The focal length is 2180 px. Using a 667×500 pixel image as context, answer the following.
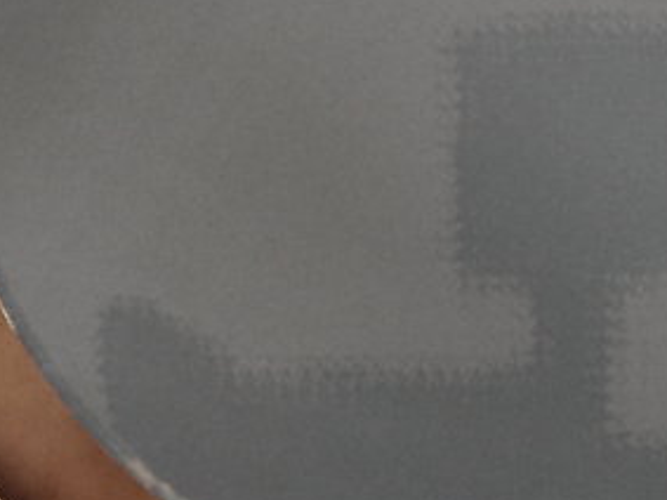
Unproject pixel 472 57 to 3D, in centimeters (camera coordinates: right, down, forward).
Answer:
(1.0, -1.4, 16.4)

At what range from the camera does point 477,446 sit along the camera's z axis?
0.543ft

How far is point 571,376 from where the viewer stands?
6.47 inches

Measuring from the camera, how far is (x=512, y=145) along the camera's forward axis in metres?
0.164

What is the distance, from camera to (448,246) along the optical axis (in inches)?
6.49

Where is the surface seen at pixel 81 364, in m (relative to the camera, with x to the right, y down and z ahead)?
(-0.019, 0.009, 0.168)

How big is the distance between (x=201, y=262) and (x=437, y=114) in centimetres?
2.1

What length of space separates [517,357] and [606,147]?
0.057 feet

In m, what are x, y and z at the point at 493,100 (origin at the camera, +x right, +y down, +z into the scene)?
(0.012, -0.011, 0.164)

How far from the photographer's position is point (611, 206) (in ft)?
0.536

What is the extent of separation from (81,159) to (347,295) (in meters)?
0.023

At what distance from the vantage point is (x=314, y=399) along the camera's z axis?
0.167m

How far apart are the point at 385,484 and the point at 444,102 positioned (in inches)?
1.16

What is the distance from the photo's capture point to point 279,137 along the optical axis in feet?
0.544

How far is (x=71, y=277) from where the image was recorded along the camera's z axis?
16.8 centimetres

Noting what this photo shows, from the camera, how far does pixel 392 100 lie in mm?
165
